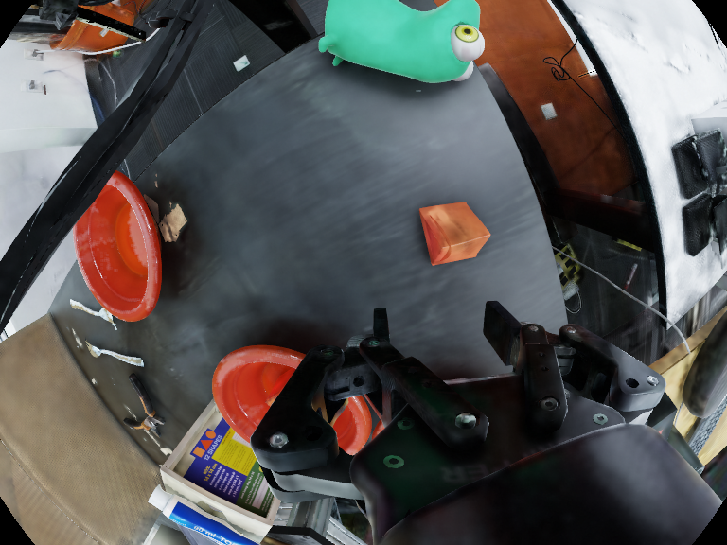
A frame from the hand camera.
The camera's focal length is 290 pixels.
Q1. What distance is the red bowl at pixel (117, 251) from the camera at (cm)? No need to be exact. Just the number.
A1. 29

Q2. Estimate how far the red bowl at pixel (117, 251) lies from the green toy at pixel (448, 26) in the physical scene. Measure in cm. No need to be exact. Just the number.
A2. 43

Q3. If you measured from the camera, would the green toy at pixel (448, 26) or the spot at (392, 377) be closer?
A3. spot at (392, 377)

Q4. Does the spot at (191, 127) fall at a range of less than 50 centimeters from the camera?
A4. Yes.

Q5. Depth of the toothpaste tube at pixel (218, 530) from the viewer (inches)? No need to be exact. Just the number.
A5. 9

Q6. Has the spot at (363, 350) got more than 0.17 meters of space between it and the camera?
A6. No.

